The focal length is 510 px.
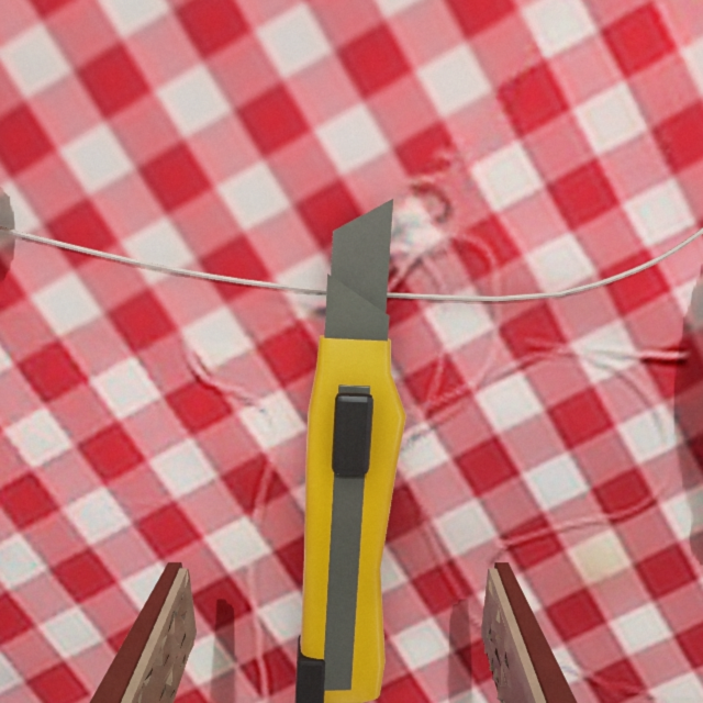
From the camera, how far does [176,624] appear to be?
120mm

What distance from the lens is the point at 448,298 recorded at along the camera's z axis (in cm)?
16.7

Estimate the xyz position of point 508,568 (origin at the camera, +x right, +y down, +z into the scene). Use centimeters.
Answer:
(4.0, 5.5, 12.9)

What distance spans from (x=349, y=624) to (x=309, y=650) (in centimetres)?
1.7

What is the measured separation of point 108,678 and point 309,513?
0.244ft

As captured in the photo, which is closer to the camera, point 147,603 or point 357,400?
point 147,603

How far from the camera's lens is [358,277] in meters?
0.16

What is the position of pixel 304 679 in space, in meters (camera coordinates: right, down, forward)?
(-0.016, 0.110, 0.171)

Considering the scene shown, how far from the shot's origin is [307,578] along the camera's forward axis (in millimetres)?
169

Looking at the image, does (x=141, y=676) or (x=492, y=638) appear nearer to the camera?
(x=141, y=676)

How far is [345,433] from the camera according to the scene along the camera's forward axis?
0.513 ft

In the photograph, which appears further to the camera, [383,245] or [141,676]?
[383,245]

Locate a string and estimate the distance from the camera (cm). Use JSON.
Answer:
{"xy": [494, 299], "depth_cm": 16.7}

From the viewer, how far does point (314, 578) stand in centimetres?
16.8

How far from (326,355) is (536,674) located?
0.316 ft

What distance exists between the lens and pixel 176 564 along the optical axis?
13.0 centimetres

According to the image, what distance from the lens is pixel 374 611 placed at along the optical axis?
17.1cm

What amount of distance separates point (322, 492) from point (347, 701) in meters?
0.08

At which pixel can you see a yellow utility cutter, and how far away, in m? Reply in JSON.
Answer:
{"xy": [356, 309], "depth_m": 0.159}
